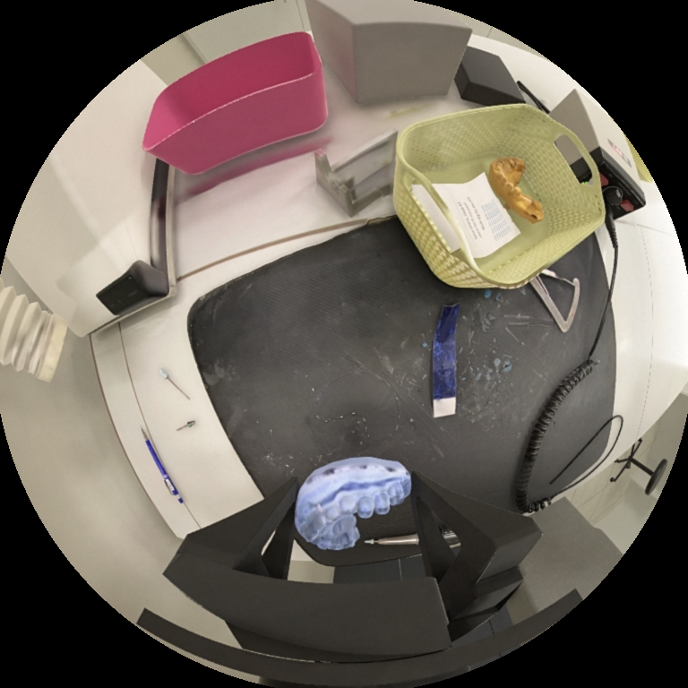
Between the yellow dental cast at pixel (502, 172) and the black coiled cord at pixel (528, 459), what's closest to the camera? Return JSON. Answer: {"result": "yellow dental cast"}
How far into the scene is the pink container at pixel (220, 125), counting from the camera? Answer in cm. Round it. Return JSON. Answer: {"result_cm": 13}
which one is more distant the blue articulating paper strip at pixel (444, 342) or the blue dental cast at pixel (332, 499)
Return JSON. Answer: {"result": "blue articulating paper strip"}
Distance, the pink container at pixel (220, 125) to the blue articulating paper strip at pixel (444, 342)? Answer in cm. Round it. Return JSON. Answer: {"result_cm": 27}
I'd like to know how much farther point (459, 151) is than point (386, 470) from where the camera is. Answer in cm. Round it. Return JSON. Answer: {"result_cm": 4}
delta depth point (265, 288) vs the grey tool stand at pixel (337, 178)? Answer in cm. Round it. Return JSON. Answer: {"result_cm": 4}
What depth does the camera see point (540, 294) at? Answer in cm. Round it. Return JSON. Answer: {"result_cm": 18}
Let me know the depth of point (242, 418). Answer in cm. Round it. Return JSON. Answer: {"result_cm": 22}
